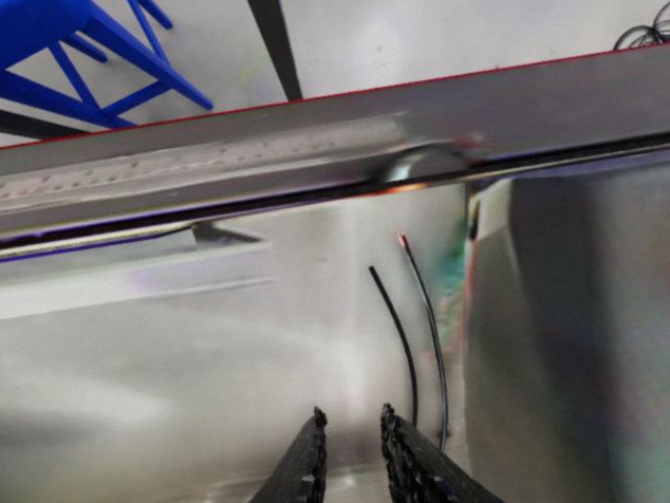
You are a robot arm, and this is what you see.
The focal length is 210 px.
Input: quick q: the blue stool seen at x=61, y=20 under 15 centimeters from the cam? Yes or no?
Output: No
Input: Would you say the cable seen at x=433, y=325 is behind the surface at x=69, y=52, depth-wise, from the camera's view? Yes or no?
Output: No
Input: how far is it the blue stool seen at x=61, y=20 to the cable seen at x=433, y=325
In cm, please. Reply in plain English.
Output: The segment joining the blue stool seen at x=61, y=20 and the cable seen at x=433, y=325 has a length of 64.8 centimeters.
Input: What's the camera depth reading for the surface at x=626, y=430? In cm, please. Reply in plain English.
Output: The z-distance from the camera to the surface at x=626, y=430 is 6.7 centimeters.
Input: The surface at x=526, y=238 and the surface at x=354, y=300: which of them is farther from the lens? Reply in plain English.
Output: Seen from the camera, of the surface at x=526, y=238 and the surface at x=354, y=300 the further one is the surface at x=354, y=300.
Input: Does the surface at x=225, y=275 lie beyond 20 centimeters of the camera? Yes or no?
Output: No
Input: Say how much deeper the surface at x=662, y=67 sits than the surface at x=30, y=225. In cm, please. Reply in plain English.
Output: Seen from the camera, the surface at x=662, y=67 lies further off than the surface at x=30, y=225 by about 2.3 centimeters.
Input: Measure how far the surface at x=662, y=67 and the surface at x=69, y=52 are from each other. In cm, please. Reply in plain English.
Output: From the surface at x=662, y=67 to the surface at x=69, y=52 it is 126.4 centimeters.
